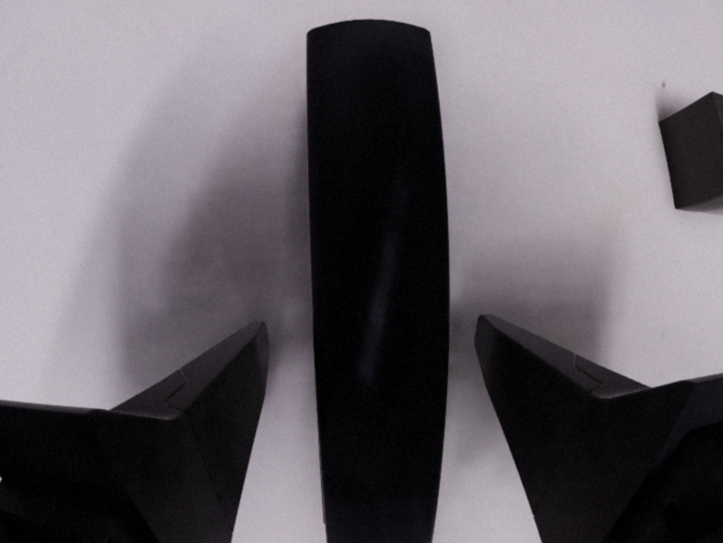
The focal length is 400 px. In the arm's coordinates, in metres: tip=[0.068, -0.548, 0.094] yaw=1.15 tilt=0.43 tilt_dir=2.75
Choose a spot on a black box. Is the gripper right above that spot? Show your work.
Black box: at (719, 162)
Spot straight below the gripper: (371, 332)
Gap right in the picture ≈ 0.132 m
Gap up in the picture ≈ 0.059 m
Picture right, in the arm's axes = (cos(yaw), sin(yaw)) = (cos(1.15), sin(1.15)) = (0.408, 0.913)
Picture up, in the arm's axes = (-sin(yaw), cos(yaw)) = (-0.913, 0.408)
Move = gap right × picture right + gap up × picture up = 0.132 × (0.408, 0.913) + 0.059 × (-0.913, 0.408) = (0.000, 0.145) m
Goal = tip + move = (0.068, -0.548) + (0.000, 0.145) = (0.068, -0.403) m
Distance to move = √(0.000² + 0.145²) = 0.145 m
Lined up (within 0.02 m)? 0.145 ≥ 0.02, so no
